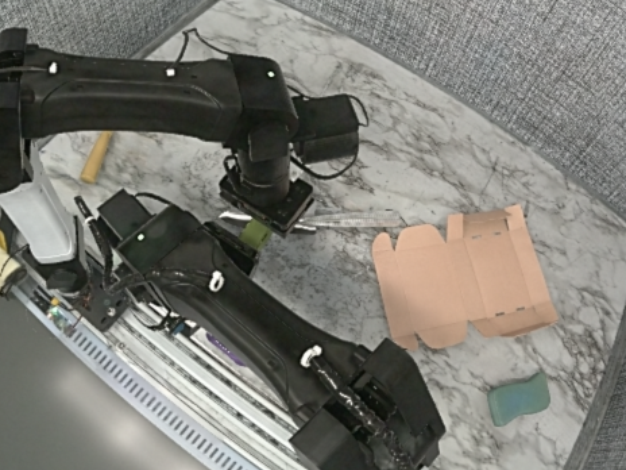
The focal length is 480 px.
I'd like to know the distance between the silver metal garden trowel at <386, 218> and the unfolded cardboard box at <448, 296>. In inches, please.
6.6 inches

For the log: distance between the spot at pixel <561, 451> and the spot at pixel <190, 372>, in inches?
25.0 inches

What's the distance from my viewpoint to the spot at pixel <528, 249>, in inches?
32.7 inches

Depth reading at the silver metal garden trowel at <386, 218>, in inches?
31.3 inches

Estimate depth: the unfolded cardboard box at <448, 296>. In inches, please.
30.6 inches

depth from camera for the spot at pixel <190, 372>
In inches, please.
26.5 inches

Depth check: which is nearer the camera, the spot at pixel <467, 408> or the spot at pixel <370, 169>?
The spot at pixel <467, 408>

